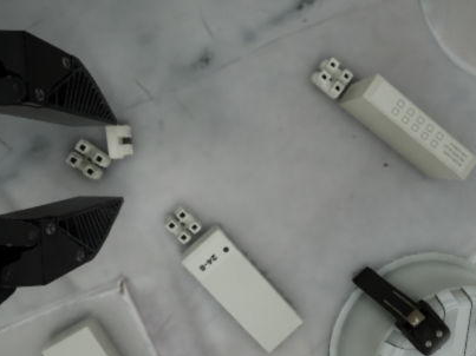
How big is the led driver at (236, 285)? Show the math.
Real size ~ 9.8 cm
Opposite edges: (196, 240), (285, 338)
Size in the image = sqrt((285 - 196)**2 + (338 - 240)**2) = 132 px
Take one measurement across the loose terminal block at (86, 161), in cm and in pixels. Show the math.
Real size ~ 1.8 cm
Opposite edges: (81, 170), (96, 148)
Size in the image = sqrt((96 - 81)**2 + (170 - 148)**2) = 27 px
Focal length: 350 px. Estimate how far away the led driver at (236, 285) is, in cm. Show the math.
Depth = focal length * real size / size in the image = 350 * 9.8 / 132 = 26.0 cm
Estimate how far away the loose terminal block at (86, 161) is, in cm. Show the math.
Depth = focal length * real size / size in the image = 350 * 1.8 / 27 = 23.3 cm
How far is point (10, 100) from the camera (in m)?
0.11
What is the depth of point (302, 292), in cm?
27.4
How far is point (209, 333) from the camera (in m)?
0.27
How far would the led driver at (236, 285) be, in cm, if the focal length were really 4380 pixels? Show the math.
Depth = focal length * real size / size in the image = 4380 * 9.8 / 132 = 325.2 cm
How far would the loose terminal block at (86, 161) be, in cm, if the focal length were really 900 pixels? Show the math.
Depth = focal length * real size / size in the image = 900 * 1.8 / 27 = 60.0 cm
